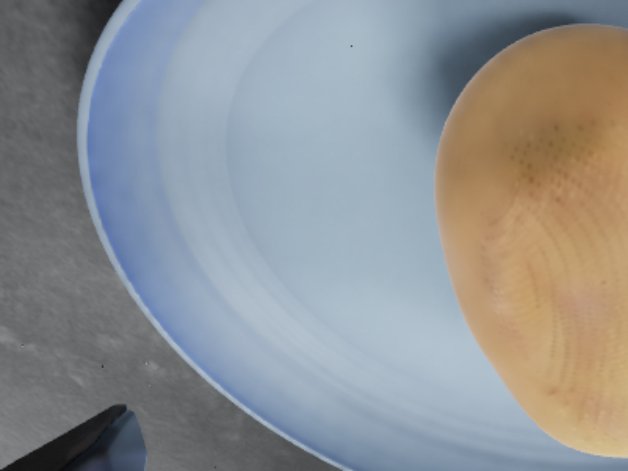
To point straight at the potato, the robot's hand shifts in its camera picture up.
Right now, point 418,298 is 13.1 centimetres from the gripper tips.
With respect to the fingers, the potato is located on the right.
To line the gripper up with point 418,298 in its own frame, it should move 0.8 centimetres to the left and 3.9 centimetres down.
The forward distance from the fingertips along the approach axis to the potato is 3.7 centimetres.
